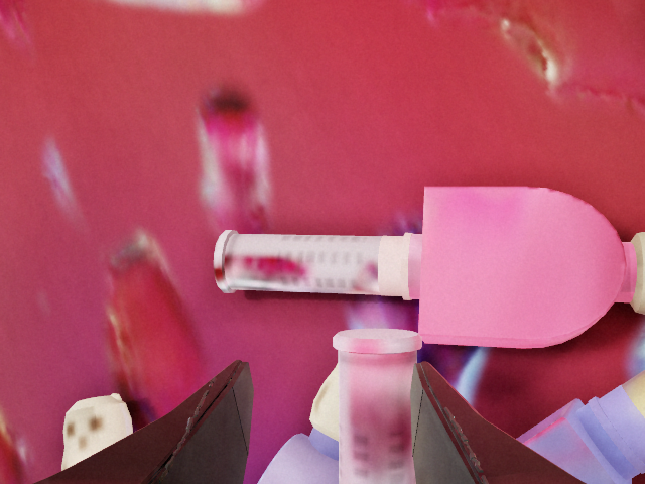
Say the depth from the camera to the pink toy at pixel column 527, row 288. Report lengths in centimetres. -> 22 centimeters
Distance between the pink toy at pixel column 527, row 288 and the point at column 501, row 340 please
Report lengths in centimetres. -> 2 centimeters
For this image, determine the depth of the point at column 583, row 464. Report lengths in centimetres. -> 18 centimeters
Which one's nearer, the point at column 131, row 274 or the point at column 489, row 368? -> the point at column 489, row 368
